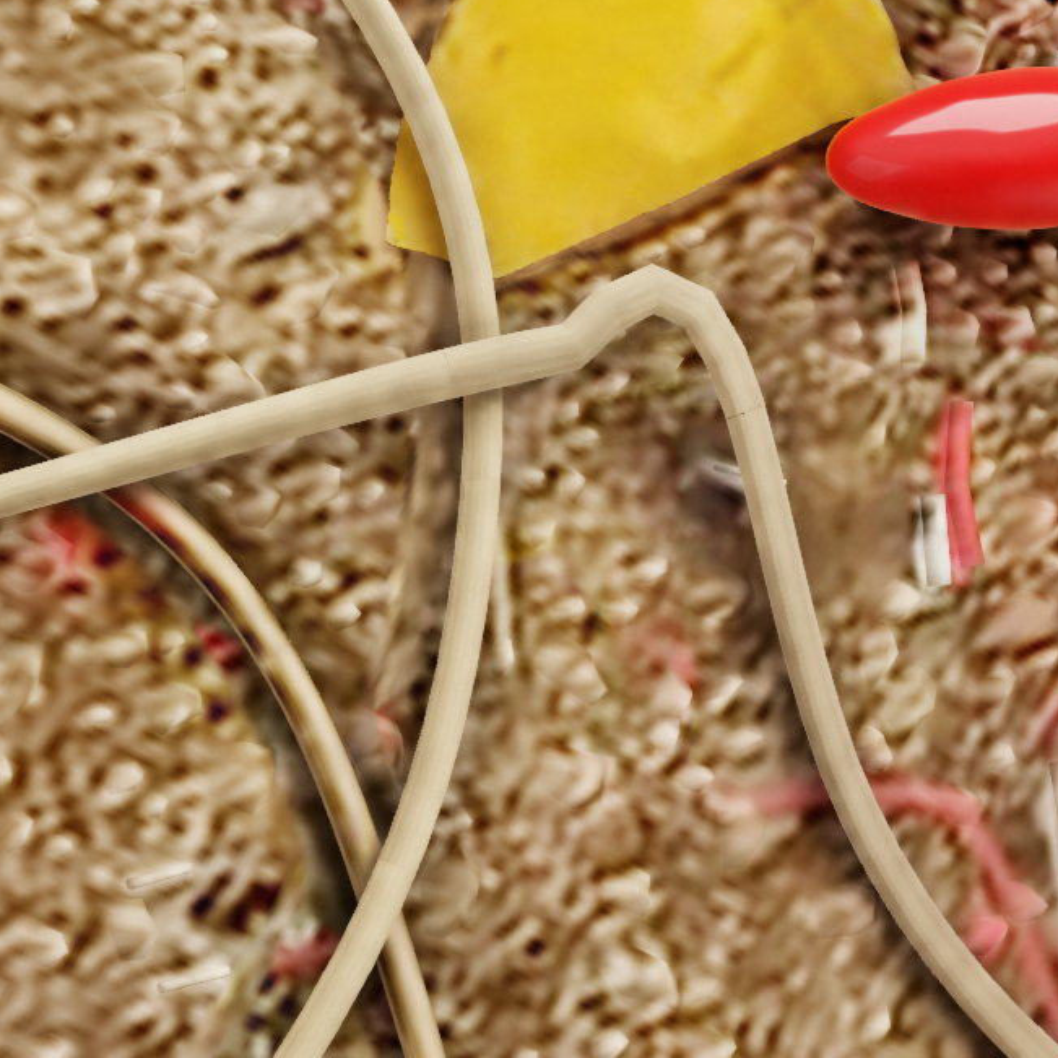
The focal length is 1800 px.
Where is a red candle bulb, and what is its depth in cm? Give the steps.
Location: (977, 135)
Edges: (1017, 68), (1027, 228)
Size in the image = sqrt((1027 - 1017)^2 + (228 - 68)^2) = 160 px
Physical size ≈ 2.3 cm
Distance from the camera = focal length * physical size / size in the image = 1800 * 2.3 / 160 = 25.9 cm
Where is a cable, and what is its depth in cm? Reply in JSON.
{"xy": [459, 213], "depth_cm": 24.3}
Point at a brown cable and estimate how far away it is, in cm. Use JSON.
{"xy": [285, 685], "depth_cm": 22.6}
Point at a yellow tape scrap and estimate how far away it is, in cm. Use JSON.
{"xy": [641, 25], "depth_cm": 26.2}
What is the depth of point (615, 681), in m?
0.25
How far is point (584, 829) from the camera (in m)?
0.24
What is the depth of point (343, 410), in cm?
22.8
